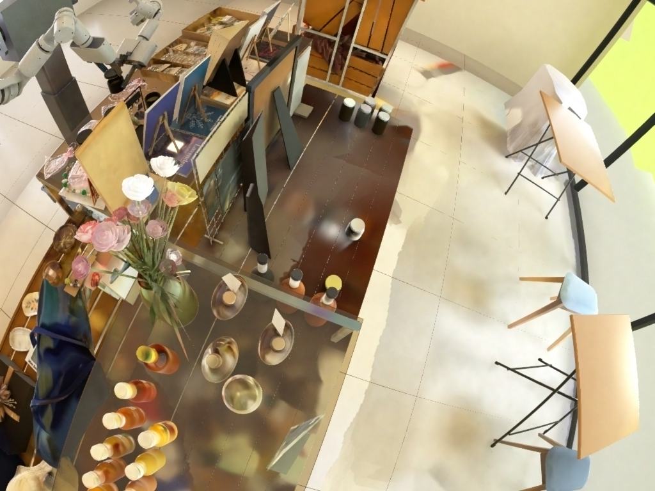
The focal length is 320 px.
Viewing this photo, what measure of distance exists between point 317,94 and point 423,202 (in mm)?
1018

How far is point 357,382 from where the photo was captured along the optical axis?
154.6 cm

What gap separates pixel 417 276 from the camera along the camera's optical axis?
187.8cm

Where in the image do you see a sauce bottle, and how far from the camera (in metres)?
(123, 390), 0.497 metres

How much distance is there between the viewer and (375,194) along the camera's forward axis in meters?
1.40

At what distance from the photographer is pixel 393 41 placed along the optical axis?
1989mm

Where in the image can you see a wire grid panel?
(231, 181)

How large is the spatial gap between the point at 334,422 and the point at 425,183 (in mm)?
1678

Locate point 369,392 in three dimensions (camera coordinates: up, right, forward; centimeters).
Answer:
(-75.8, 21.6, 153.3)

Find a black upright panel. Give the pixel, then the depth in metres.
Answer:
(256, 233), 1.046 metres

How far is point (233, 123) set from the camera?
34.74 inches

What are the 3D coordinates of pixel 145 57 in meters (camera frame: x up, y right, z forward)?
(0.659, -0.639, 0.873)

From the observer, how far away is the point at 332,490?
4.183ft

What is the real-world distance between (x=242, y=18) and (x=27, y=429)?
2038mm

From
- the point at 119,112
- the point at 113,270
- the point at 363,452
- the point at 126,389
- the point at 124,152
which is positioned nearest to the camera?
the point at 126,389

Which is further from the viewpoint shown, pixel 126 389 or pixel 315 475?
pixel 315 475

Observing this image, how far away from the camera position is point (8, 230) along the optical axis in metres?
1.43

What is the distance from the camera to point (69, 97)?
3.249 feet

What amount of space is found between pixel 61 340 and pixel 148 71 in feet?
3.43

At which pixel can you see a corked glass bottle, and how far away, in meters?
[227, 303], 0.679 meters
